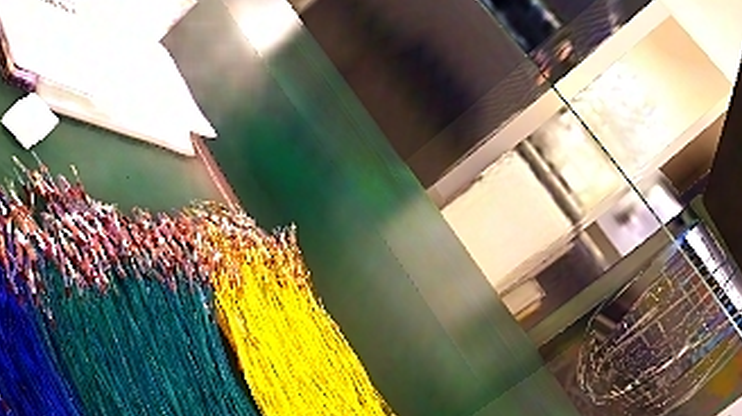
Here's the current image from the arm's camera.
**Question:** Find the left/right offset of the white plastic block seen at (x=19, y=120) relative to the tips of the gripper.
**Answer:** 18.5 centimetres left

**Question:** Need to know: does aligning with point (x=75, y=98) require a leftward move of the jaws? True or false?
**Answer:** true

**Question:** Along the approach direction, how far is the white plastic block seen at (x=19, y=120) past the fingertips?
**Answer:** 28.6 centimetres

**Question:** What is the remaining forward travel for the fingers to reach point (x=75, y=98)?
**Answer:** 35.9 centimetres

